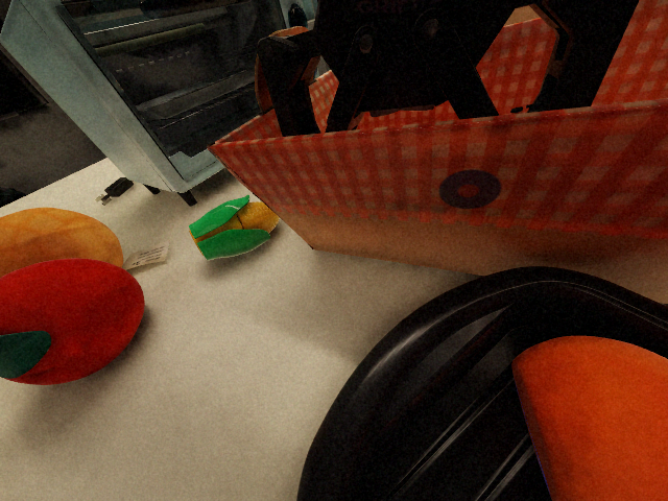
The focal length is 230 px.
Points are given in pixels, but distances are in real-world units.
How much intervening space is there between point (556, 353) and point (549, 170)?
5.7 centimetres

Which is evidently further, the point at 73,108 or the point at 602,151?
the point at 73,108

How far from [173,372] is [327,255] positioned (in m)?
0.128

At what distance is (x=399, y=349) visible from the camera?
0.310 feet

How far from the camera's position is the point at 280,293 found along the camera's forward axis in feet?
0.564

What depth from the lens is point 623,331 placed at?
0.090m

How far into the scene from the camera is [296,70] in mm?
116

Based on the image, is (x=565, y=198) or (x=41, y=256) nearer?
(x=565, y=198)

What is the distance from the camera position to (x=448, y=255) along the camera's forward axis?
0.135 metres

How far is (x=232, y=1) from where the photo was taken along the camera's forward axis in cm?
24.4

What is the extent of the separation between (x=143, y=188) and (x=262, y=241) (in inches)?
14.77

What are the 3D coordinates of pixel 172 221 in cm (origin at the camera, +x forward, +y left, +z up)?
(30.0, 21.0, 3.7)

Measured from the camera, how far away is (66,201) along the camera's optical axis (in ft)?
1.593

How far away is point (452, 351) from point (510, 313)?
37 millimetres

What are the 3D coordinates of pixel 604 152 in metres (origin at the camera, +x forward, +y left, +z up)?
(0.064, -0.075, 0.027)

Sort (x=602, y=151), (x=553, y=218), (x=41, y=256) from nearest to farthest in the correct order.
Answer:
(x=602, y=151) → (x=553, y=218) → (x=41, y=256)

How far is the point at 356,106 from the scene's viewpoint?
0.113 metres

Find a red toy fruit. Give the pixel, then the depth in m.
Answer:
[78, 307], 0.137 m
